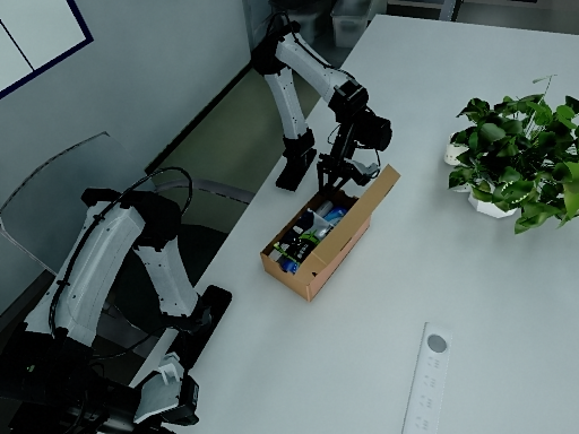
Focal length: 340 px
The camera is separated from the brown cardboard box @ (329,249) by 67.1 centimeters.
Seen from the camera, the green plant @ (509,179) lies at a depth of 77.0 centimeters.
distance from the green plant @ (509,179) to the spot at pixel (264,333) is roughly 66.4 centimeters
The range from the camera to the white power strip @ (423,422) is 68.3 centimeters.
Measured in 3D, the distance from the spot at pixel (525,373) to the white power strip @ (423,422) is 24.8 centimeters.
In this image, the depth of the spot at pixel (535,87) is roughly 135.2 centimeters.
